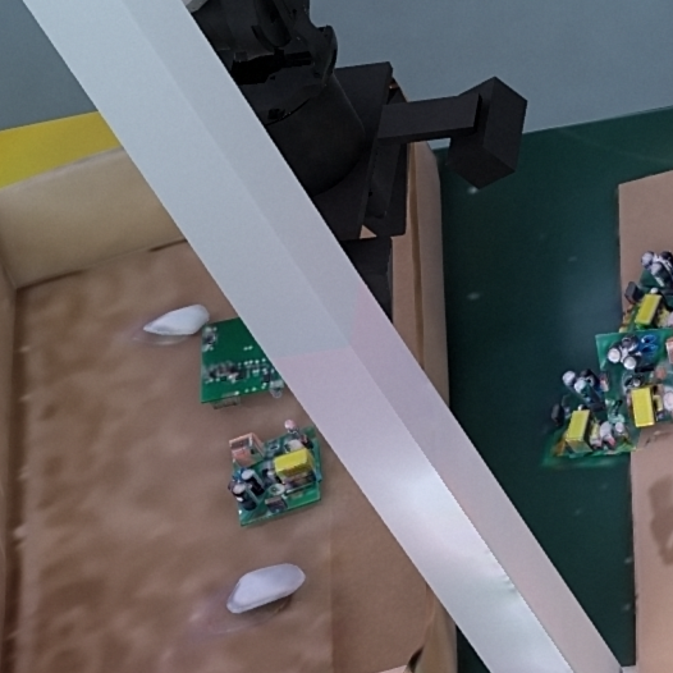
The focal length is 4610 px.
Query: Of the white cap seen at (264, 591) and the white frame bar seen at (143, 85), which lies nearer to the camera?
(A) the white cap
(B) the white frame bar
Result: (B) the white frame bar
Query: How much distance separates the camera from the surface at (193, 525)?
(A) 6.76 metres
(B) 2.33 metres
(C) 3.97 metres
(D) 1.37 metres
Result: (B) 2.33 metres
Query: Looking at this photo, what's the depth of the surface at (55, 415)?
(A) 2.41 metres
(B) 4.28 metres
Result: (A) 2.41 metres
Query: Distance from camera: which is greater, the surface at (271, 442) or the surface at (191, 60)?
(A) the surface at (271, 442)
(B) the surface at (191, 60)
Result: (A) the surface at (271, 442)
Query: Where along the depth axis is the surface at (338, 538), counting from the camera?
(A) 1.20 metres
(B) 2.29 metres
Result: (B) 2.29 metres
Query: Give the depth of the surface at (100, 72) relative to the camera.
(A) 1.79 metres
(B) 1.02 metres
Result: (A) 1.79 metres
Query: Say the depth of the surface at (529, 642).
(A) 7.22 metres
(B) 4.78 metres
(C) 2.09 metres
(D) 3.16 metres
Result: (C) 2.09 metres
Query: How distant is the white frame bar seen at (143, 85) from the white cap seen at (264, 591)?
(A) 0.53 metres
(B) 0.87 metres
Result: (A) 0.53 metres
